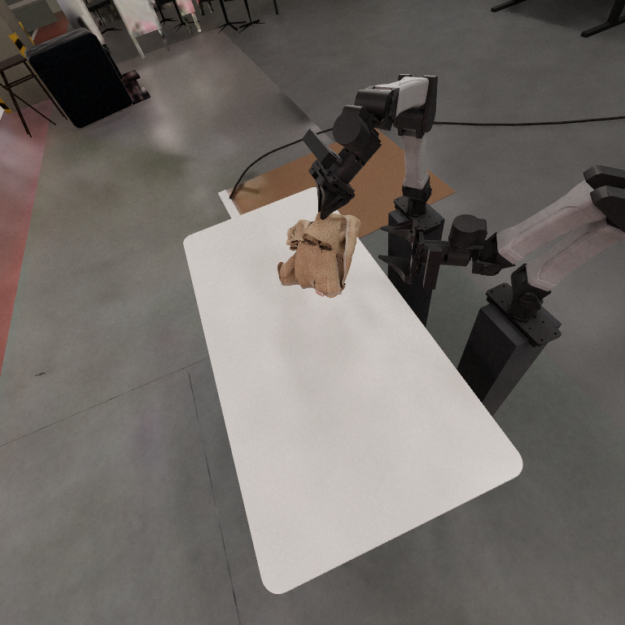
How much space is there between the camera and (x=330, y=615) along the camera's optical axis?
1244 millimetres

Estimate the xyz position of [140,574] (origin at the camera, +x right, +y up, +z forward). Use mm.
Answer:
(-713, -1087, 1424)

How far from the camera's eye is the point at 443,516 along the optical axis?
4.447 feet

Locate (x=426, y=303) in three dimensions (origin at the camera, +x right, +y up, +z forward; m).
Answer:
(0.520, 0.039, 1.575)

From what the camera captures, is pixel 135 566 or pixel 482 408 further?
pixel 135 566

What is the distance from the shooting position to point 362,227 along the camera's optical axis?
7.829 feet

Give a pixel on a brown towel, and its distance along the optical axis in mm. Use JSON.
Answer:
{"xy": [328, 240], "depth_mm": 814}

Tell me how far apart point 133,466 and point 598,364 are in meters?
2.260

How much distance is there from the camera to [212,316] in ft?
3.648

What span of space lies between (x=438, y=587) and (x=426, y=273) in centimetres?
119.7

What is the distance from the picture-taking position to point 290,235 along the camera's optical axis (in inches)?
35.09

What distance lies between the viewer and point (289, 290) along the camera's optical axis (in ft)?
3.686

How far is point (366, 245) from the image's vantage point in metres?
2.285

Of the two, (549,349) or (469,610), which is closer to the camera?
(469,610)

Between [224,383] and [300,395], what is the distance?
225mm

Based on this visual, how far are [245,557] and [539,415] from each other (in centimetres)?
138.2

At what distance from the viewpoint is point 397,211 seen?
4.121ft

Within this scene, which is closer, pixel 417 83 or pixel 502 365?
pixel 417 83
